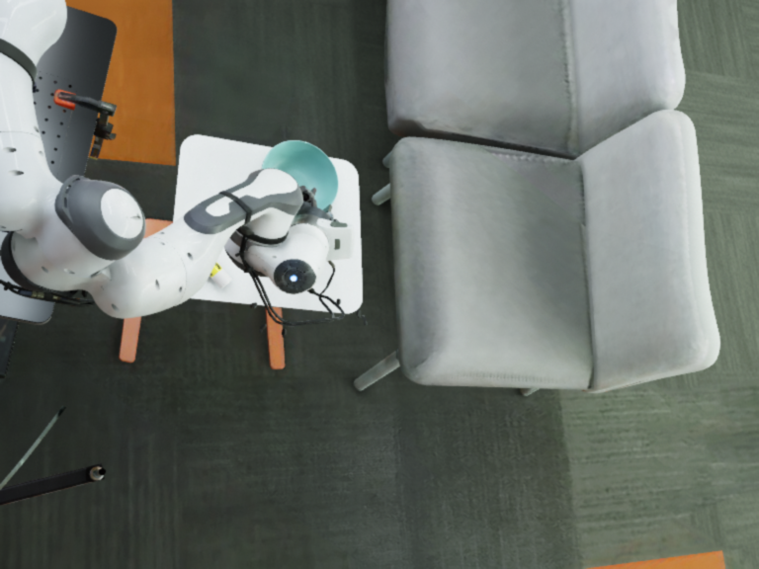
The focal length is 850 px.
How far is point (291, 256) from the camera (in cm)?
142.8
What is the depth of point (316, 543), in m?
2.316
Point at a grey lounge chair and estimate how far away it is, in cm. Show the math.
Location: (474, 215)
Edges: (394, 276), (704, 243)
Size in the image = sqrt((704 - 394)^2 + (276 - 243)^2) = 312 px
Real size: about 75.9 cm
Distance from the camera = focal length * real size / size in the image = 850 * 75.9 / 312 = 206.8 cm
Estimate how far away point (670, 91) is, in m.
2.228
